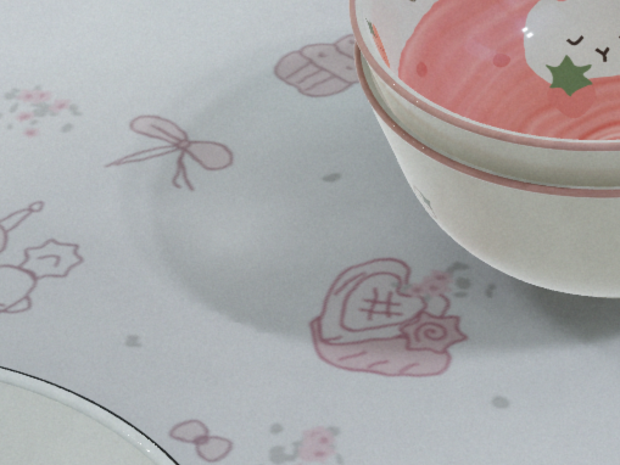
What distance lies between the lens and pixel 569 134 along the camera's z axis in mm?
852

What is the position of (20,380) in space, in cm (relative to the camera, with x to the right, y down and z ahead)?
(-6.3, 3.2, 75.7)

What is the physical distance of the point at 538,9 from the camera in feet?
2.85

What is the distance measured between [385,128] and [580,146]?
0.06 metres

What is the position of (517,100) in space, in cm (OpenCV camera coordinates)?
(5.1, -3.3, 85.9)

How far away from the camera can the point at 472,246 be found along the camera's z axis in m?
0.81

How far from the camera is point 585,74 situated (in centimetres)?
86.5

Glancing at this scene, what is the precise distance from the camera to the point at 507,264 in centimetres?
81.1

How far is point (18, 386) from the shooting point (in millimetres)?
757

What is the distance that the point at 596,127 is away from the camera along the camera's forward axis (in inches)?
33.61

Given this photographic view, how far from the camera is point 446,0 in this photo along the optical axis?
0.86 m

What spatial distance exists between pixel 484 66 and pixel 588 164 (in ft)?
0.31

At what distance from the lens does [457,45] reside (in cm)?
85.8

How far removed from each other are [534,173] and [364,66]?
6.1 cm

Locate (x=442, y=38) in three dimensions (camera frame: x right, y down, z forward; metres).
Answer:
(0.033, -0.048, 0.856)
